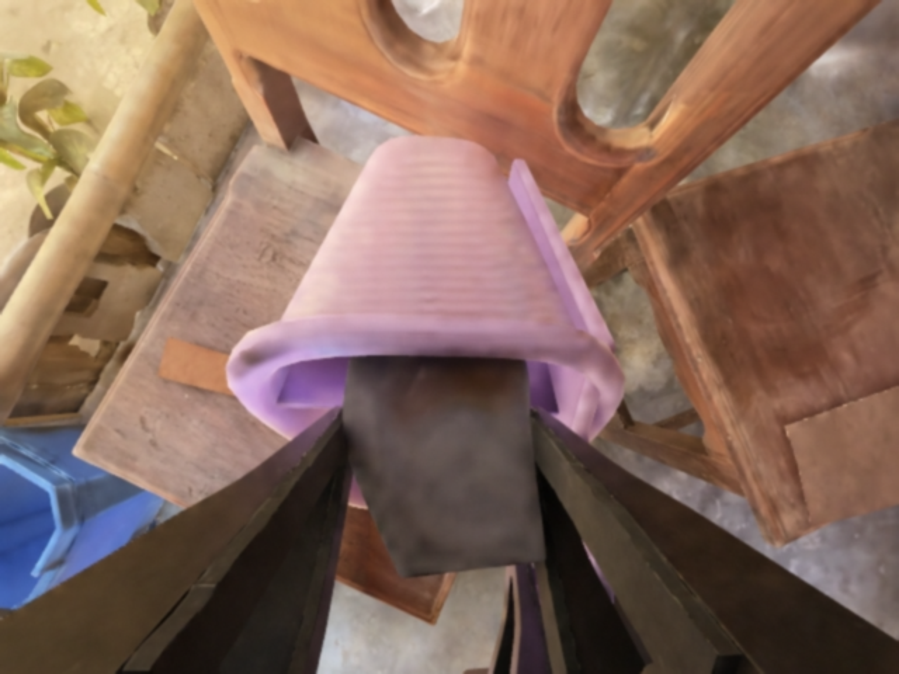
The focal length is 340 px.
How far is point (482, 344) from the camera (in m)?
0.084
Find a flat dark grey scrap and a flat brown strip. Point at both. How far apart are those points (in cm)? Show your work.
Flat dark grey scrap: at (437, 434), depth ≈ 8.4 cm
Flat brown strip: at (177, 368), depth ≈ 37.6 cm
Gap in the image plane ≈ 29.5 cm
Depth gap = 37.6 - 8.4 = 29.2 cm
Total distance = sqrt(gap in the image plane^2 + depth gap^2) = sqrt(29.5^2 + 29.2^2) = 41.5 cm
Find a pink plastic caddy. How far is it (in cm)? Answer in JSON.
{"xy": [379, 285], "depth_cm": 10.0}
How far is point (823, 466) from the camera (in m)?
0.385
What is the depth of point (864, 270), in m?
0.419
